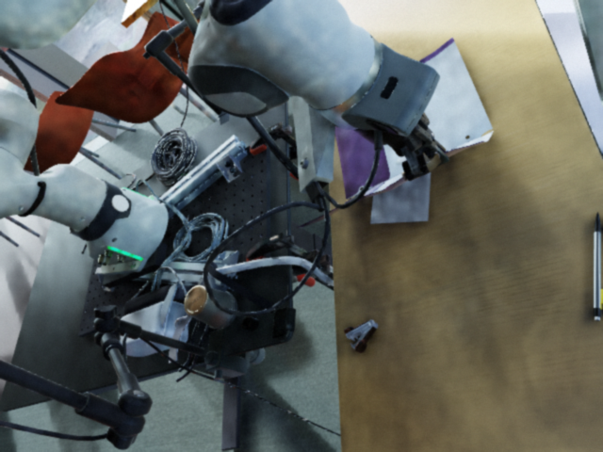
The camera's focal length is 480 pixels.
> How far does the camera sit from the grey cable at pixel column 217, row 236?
~95.5 centimeters.
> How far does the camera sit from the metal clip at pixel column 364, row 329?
~77.2 centimeters.
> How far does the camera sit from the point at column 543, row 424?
~58.4 centimeters.
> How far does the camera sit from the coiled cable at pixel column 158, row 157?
~123.9 centimeters.
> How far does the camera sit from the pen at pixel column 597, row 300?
~59.6 centimeters.
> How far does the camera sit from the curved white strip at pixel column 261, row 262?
~84.0 centimeters.
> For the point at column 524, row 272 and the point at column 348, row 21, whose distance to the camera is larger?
The point at column 524, row 272.
